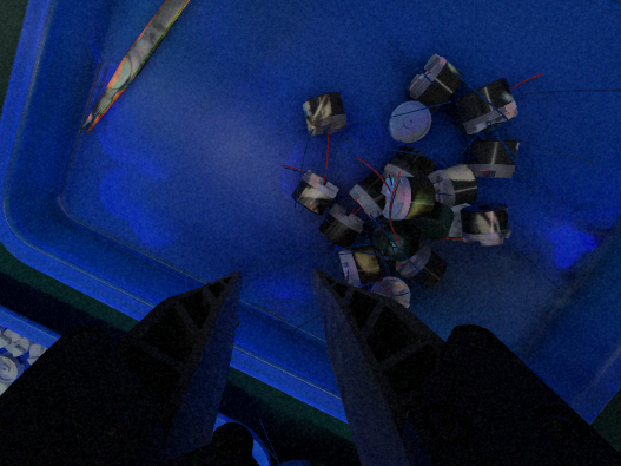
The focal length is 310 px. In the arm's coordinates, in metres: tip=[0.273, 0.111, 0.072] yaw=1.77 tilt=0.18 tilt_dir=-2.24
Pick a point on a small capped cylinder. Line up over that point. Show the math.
Small capped cylinder: at (483, 227)
Spot straight below the gripper: (288, 251)
Gap right in the image ≈ 0.092 m
Gap up in the image ≈ 0.019 m
Image right, in the arm's axes = (cos(yaw), sin(yaw)) = (cos(1.77), sin(1.77)) = (-0.198, 0.980)
Image up, in the arm's axes = (-sin(yaw), cos(yaw)) = (-0.980, -0.198)
Move = gap right × image right + gap up × image up = 0.092 × (-0.198, 0.980) + 0.019 × (-0.980, -0.198) = (-0.037, 0.086) m
New position = tip + move = (0.273, 0.111) + (-0.037, 0.086) = (0.236, 0.197) m
Distance to move = √((-0.037)² + 0.086²) = 0.094 m
Lined up to begin with (within 0.02 m)? 0.094 ≥ 0.02, so no
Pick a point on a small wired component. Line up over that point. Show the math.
Small wired component: at (396, 230)
Spot straight below the gripper: (288, 251)
Gap right in the image ≈ 0.053 m
Gap up in the image ≈ 0.018 m
Image right, in the arm's axes = (cos(yaw), sin(yaw)) = (cos(1.77), sin(1.77)) = (-0.198, 0.980)
Image up, in the arm's axes = (-sin(yaw), cos(yaw)) = (-0.980, -0.198)
Move = gap right × image right + gap up × image up = 0.053 × (-0.198, 0.980) + 0.018 × (-0.980, -0.198) = (-0.028, 0.048) m
New position = tip + move = (0.273, 0.111) + (-0.028, 0.048) = (0.245, 0.159) m
Distance to move = √((-0.028)² + 0.048²) = 0.056 m
Lined up to begin with (within 0.02 m)? 0.056 ≥ 0.02, so no
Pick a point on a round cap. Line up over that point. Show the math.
Round cap: at (408, 126)
Spot straight below the gripper: (288, 251)
Gap right in the image ≈ 0.061 m
Gap up in the image ≈ 0.067 m
Image right, in the arm's axes = (cos(yaw), sin(yaw)) = (cos(1.77), sin(1.77)) = (-0.198, 0.980)
Image up, in the arm's axes = (-sin(yaw), cos(yaw)) = (-0.980, -0.198)
Move = gap right × image right + gap up × image up = 0.061 × (-0.198, 0.980) + 0.067 × (-0.980, -0.198) = (-0.078, 0.047) m
New position = tip + move = (0.273, 0.111) + (-0.078, 0.047) = (0.195, 0.158) m
Distance to move = √((-0.078)² + 0.047²) = 0.091 m
Lined up to begin with (within 0.02 m)? 0.091 ≥ 0.02, so no
